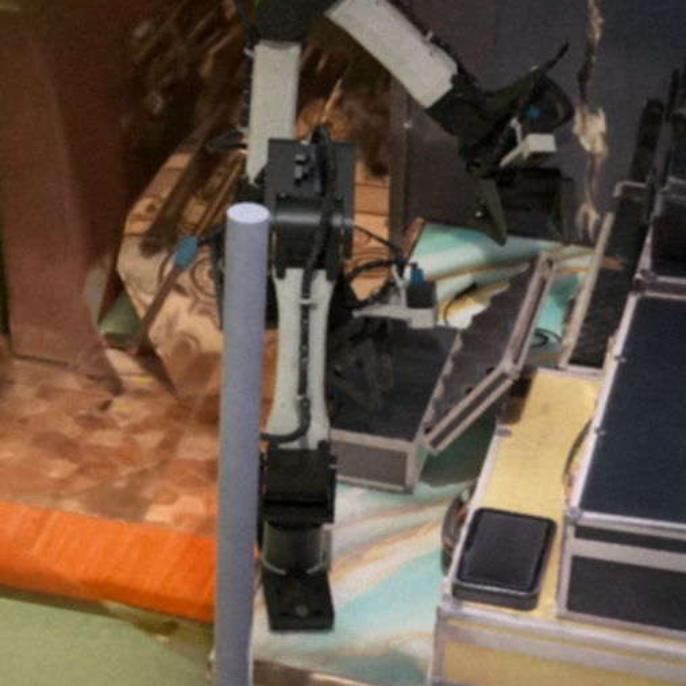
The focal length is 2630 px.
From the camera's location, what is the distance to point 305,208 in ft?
8.586

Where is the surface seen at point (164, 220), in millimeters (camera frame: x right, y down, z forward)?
(-295, -202, 4332)

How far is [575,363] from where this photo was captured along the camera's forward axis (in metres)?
3.008

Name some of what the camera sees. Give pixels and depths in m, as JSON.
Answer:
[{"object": "tripod stand", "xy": [246, 258], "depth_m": 2.150}, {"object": "flat black box", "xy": [492, 563], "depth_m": 2.616}, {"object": "black flight case", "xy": [663, 282], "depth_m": 2.904}]

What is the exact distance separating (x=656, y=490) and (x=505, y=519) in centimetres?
19.6

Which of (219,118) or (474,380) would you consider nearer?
(474,380)

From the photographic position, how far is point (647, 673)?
100.79 inches

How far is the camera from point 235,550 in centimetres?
230.0

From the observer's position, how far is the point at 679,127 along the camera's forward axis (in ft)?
10.345

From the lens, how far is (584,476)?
2573mm

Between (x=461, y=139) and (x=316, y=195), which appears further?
(x=461, y=139)

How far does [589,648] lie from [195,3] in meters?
2.297

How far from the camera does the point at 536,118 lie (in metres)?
3.063

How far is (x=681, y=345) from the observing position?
280.9cm

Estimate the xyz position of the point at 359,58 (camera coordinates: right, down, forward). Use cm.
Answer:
(3.0, -51.0, 471.1)

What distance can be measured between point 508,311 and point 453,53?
377 millimetres

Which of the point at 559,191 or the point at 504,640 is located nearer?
the point at 504,640

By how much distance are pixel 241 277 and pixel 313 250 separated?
44.2cm
